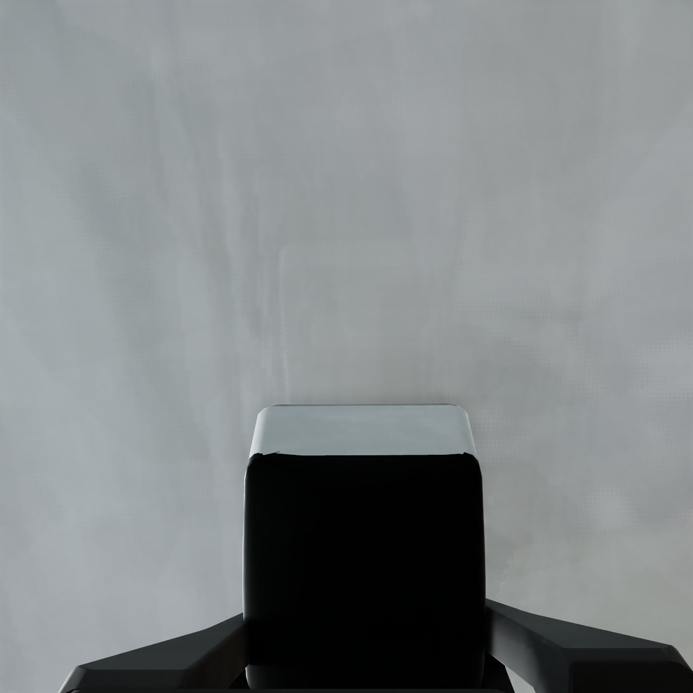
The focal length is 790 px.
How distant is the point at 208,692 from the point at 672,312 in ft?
0.547

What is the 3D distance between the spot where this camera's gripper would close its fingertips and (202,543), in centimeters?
8.4

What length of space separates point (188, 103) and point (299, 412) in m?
0.081

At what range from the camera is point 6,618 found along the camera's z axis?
27.6 centimetres

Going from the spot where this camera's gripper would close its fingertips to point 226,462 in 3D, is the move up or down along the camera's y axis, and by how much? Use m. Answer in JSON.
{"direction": "up", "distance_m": 0.034}

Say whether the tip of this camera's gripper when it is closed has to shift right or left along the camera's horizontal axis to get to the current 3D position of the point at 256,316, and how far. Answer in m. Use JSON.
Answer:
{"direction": "left", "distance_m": 0.030}

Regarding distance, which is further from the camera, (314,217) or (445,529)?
(314,217)

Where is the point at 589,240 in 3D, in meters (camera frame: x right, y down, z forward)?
(0.065, -0.029, 0.213)

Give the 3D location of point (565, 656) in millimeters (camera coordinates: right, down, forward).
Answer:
(34, 48, 121)

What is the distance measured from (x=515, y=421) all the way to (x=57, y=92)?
15.6cm

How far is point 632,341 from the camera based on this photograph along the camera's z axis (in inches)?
8.97

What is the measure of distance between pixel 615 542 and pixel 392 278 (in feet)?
0.405

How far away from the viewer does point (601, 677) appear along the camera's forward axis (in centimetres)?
12.0

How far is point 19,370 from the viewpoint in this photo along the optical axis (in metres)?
0.229

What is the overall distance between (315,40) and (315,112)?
1.7 cm

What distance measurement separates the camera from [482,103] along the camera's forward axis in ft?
0.641

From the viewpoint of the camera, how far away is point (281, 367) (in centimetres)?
23.0

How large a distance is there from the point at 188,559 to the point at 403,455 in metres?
0.127

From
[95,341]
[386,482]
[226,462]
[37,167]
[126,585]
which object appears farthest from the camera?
[126,585]

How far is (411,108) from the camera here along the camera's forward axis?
0.196 m

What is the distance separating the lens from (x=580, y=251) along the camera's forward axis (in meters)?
0.214

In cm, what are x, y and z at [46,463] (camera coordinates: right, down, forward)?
(-9.3, 3.6, 24.5)

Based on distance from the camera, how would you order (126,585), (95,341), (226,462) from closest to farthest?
(95,341), (226,462), (126,585)

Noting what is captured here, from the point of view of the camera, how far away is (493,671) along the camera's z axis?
18.0 cm

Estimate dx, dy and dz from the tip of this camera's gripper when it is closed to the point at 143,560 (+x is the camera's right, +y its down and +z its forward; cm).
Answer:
(-7.2, 0.2, 6.8)

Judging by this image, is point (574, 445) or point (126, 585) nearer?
point (574, 445)

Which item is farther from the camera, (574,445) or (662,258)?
(574,445)
